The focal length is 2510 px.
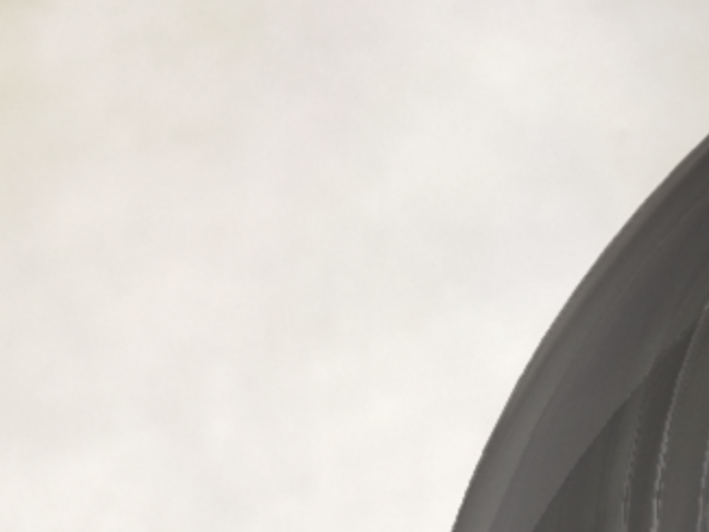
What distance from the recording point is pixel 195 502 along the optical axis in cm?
35.5

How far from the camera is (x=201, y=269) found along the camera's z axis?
349 mm

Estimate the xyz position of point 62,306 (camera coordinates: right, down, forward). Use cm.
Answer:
(-4.1, 0.6, 35.6)

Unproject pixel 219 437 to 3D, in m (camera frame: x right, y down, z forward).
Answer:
(-0.019, 0.024, 0.352)

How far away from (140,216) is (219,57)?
2.5 cm

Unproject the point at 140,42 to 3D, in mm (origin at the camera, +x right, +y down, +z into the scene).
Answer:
(-29, -31, 346)

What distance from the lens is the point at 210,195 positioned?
347 mm

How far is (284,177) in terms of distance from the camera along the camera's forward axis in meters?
0.343

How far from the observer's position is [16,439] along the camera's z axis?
362 mm

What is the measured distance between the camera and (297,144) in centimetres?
34.2

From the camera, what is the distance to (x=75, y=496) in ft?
1.182

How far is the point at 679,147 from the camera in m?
0.327

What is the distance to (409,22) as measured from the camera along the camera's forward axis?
0.335 m
